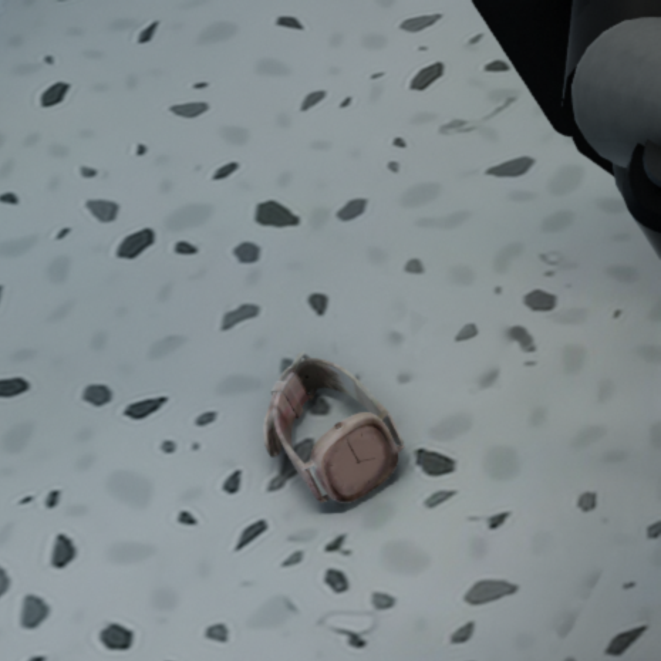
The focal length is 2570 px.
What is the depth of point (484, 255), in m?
1.100
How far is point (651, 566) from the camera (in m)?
0.955
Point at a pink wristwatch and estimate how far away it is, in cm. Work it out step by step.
Pixel: (344, 457)
Edges: (294, 467), (368, 389)
Apparent size = √((368 − 294)² + (467 − 389)²) = 108 px
Actual size ≈ 4.4 cm
Distance = focal length × actual size ÷ apparent size = 2570 × 4.4 ÷ 108 = 104.7 cm
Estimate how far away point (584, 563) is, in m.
0.965
